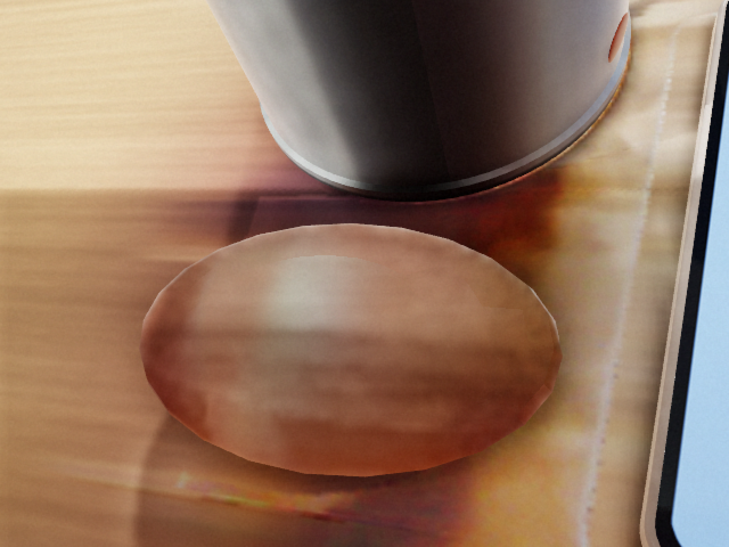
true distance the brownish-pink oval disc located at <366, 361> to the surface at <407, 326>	0.5 in.
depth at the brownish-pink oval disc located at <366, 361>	6.0 in.
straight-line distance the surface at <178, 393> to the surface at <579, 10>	5.7 in.
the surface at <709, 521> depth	5.4 in.
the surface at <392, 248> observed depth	6.6 in.
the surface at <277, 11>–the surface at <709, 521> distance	6.0 in.
